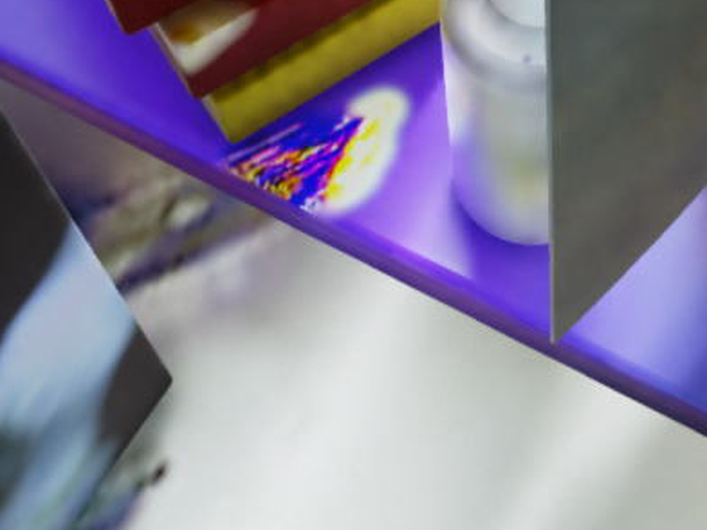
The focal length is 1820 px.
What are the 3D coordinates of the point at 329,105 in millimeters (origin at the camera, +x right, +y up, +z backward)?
(-6, 43, -491)

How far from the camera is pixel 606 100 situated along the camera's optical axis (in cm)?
32.3

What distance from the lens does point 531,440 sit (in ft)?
1.50

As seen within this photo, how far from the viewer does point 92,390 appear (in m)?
0.42

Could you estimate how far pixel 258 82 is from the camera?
46.5 cm

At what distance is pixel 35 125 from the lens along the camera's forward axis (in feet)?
1.63

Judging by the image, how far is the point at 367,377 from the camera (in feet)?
1.53

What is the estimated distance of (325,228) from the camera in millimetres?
483

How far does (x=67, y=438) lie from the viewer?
1.385 ft

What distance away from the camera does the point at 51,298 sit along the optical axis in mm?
371
